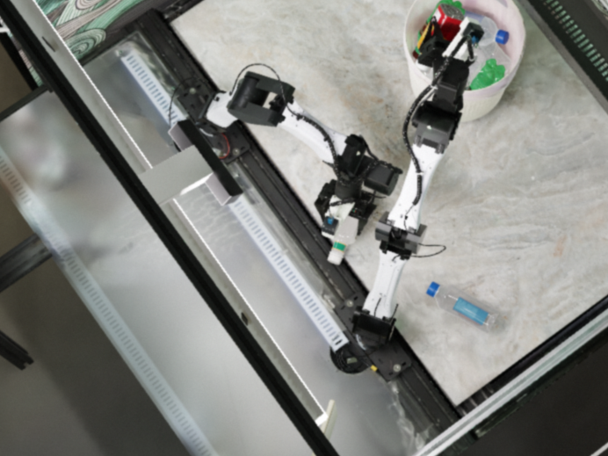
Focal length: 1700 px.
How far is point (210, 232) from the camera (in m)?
3.788
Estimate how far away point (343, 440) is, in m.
3.676
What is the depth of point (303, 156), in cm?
383.8
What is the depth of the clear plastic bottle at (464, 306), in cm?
371.4
